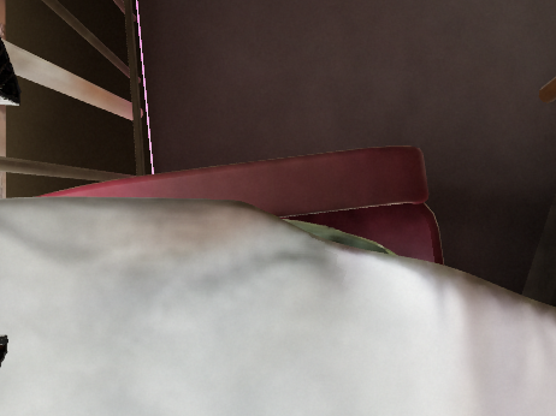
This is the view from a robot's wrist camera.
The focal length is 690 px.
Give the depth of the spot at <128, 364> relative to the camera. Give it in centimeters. 21.4 centimeters or so.
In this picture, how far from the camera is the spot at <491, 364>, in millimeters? Looks like 208 millimeters.
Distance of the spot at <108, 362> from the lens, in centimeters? That's 21.5 centimeters.
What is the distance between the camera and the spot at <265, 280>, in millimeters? Looks like 212 millimeters.
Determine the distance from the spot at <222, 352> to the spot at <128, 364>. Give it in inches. roughly 1.2 inches
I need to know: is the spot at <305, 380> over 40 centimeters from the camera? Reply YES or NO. NO
